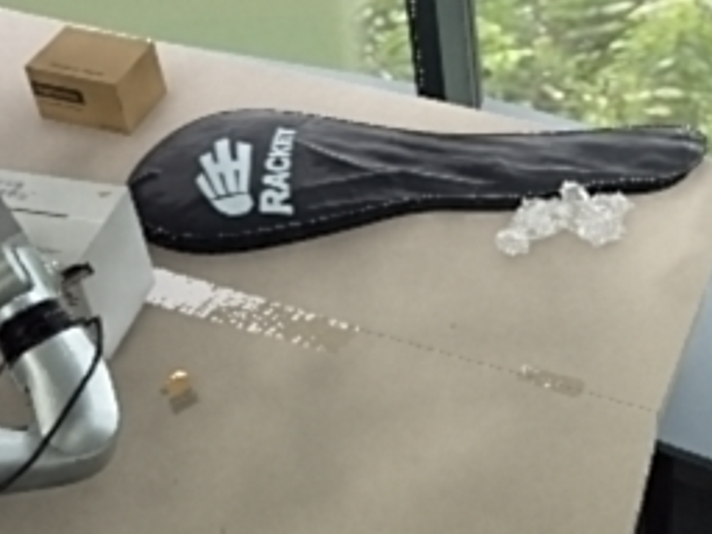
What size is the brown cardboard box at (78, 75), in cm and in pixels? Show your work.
Real span ≈ 17.7 cm
Endpoints: (25, 65), (166, 93)
Span in pixels = √((166 - 25)² + (93 - 65)²) = 144 px
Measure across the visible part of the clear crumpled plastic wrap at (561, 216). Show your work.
Real span ≈ 13.0 cm
Endpoints: (515, 221), (627, 209)
Span in pixels = √((627 - 515)² + (221 - 209)²) = 113 px
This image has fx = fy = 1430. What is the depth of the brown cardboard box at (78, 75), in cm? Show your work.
Distance = focal length × real span / span in pixels = 1430 × 17.7 / 144 = 175.8 cm
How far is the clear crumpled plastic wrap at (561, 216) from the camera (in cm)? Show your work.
Distance = focal length × real span / span in pixels = 1430 × 13.0 / 113 = 164.5 cm
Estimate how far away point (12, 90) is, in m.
1.89
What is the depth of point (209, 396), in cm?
147.3
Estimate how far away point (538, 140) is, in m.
1.74
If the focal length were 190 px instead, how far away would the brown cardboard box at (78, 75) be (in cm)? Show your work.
Distance = focal length × real span / span in pixels = 190 × 17.7 / 144 = 23.4 cm
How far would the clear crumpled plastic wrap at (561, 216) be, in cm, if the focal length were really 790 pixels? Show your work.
Distance = focal length × real span / span in pixels = 790 × 13.0 / 113 = 90.9 cm
